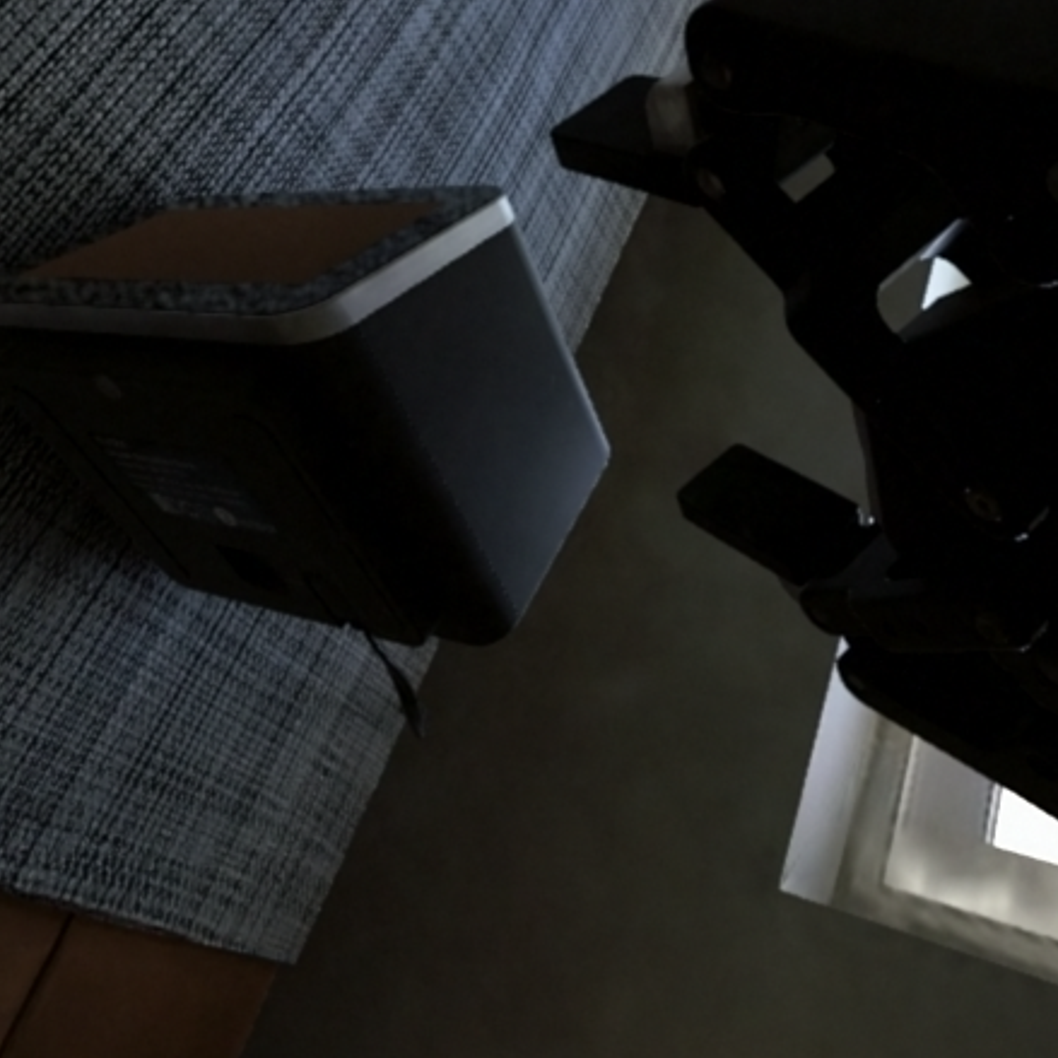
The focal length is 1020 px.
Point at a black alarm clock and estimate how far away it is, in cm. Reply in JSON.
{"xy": [232, 408], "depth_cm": 16.2}
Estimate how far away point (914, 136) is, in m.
0.110
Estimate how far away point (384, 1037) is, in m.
0.352
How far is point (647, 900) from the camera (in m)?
0.342
